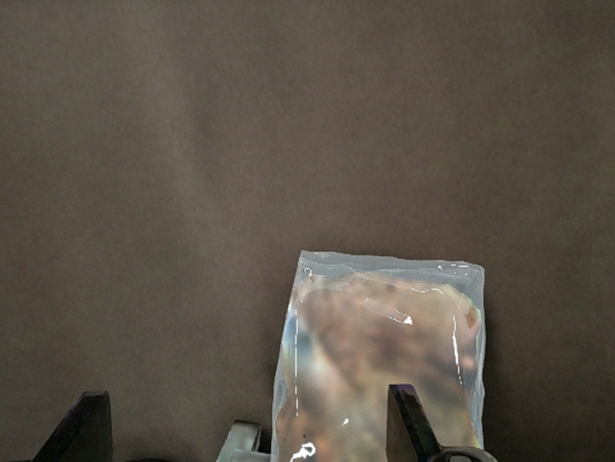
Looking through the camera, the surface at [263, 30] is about 19.7cm away.
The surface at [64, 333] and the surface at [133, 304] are 3.5cm apart.
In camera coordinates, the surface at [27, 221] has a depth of 22.8cm.
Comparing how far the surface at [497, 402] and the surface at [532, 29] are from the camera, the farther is the surface at [497, 402].
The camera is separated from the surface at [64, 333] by 23.9cm.
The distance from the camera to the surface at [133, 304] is 23.1cm.
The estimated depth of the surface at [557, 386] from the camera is 21.6cm.
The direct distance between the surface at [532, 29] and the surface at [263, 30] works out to 9.2cm.
